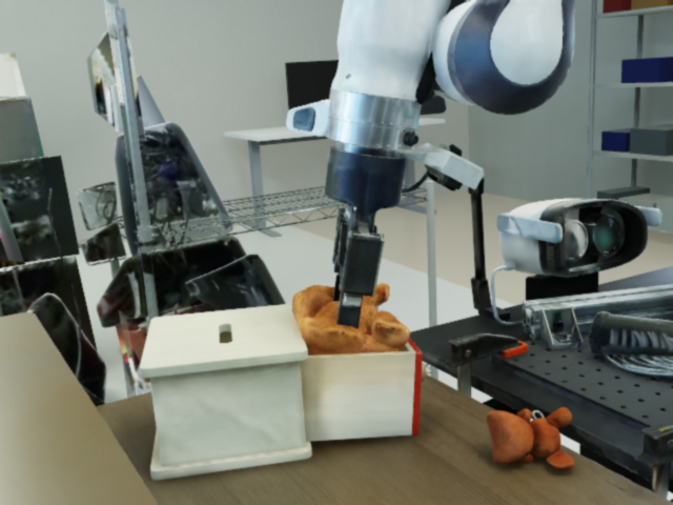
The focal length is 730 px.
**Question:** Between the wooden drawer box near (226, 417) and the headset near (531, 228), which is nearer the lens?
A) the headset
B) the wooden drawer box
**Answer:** B

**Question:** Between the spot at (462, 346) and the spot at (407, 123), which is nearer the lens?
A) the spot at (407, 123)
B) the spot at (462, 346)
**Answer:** A

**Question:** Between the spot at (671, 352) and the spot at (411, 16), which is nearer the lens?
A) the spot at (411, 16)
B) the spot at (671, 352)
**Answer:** A

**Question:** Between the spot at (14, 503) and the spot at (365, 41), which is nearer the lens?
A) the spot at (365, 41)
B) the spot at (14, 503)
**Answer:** B

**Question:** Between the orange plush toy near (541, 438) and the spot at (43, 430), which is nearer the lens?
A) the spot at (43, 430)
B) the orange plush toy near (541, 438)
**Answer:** A

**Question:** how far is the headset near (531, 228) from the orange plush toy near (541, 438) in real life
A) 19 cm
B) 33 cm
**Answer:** B

